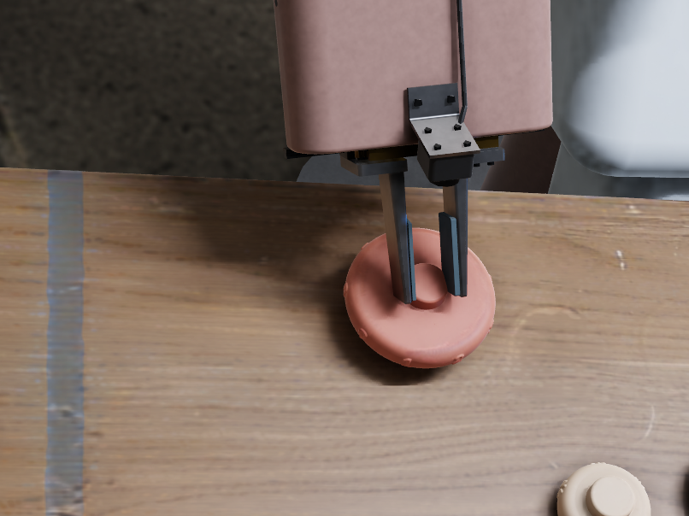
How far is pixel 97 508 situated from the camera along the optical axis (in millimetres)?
1113

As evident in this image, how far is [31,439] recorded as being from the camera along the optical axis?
1.125m

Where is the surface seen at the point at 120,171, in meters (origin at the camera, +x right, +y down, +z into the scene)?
(-0.231, -0.090, 2.225)

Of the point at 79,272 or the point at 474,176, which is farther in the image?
the point at 474,176

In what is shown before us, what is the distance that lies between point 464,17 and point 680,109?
18.08 inches

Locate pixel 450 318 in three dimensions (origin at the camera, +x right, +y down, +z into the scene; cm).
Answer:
(5.8, 3.3, 117.0)

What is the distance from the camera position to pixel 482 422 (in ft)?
3.857

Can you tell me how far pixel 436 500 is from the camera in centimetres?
114.8

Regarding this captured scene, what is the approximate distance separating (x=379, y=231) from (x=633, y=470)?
0.644 ft

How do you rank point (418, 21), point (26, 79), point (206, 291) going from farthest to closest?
1. point (26, 79)
2. point (206, 291)
3. point (418, 21)

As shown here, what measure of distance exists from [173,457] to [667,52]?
556 mm

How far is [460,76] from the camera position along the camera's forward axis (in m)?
1.121

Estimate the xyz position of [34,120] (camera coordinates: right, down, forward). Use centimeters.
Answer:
(-32.2, -14.4, 223.7)

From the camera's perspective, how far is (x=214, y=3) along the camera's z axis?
2.348 metres

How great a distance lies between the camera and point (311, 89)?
1104 millimetres

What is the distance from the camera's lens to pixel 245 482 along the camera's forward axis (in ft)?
3.721

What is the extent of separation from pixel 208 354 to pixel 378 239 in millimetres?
114

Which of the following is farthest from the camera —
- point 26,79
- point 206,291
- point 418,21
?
point 26,79

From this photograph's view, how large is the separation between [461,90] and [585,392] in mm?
192

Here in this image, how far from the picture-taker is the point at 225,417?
1.150m

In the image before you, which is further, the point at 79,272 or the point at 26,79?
the point at 26,79

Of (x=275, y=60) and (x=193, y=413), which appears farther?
(x=275, y=60)

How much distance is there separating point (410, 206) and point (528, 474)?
174 millimetres
